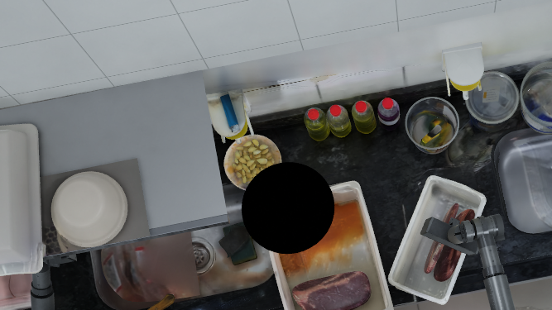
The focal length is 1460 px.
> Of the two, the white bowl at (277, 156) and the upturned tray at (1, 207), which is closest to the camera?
upturned tray
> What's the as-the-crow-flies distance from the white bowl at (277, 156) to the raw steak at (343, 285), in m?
0.42
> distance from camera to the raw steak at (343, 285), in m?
4.04
